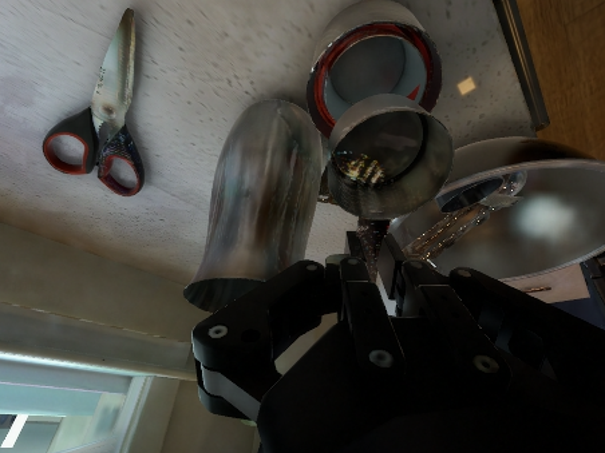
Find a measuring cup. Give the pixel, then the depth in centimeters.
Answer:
(402, 174), 15.7 centimeters

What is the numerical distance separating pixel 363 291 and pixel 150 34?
9.02 inches

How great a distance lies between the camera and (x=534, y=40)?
3.165ft

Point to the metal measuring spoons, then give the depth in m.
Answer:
(416,243), 0.284 m

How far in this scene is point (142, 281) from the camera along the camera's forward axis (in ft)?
1.854

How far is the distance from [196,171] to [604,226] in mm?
392

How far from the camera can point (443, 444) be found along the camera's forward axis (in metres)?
0.037

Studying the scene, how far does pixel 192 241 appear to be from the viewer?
1.491 ft

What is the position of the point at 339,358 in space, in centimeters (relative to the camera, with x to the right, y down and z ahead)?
(1.0, 3.6, 7.9)

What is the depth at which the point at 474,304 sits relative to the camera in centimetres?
12.2

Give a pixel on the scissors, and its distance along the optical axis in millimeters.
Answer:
(86, 127), 265 millimeters

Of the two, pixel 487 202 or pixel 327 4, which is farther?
pixel 487 202

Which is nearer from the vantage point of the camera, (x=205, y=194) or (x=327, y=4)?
(x=327, y=4)

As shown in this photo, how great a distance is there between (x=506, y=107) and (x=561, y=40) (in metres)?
1.170

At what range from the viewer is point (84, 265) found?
508 millimetres

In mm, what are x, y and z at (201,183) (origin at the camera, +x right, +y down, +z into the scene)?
(-116, -50, 337)

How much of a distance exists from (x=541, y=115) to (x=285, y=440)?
0.394 metres

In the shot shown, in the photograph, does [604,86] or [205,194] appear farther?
[604,86]

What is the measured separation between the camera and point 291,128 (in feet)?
0.705

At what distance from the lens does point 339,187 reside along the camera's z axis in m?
0.147
